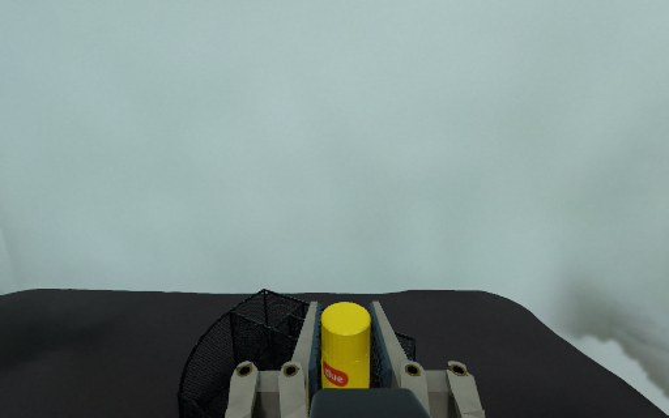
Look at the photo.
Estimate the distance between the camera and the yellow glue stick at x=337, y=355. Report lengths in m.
0.134

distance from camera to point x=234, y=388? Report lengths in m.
0.087

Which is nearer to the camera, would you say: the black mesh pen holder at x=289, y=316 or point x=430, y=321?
black mesh pen holder at x=289, y=316

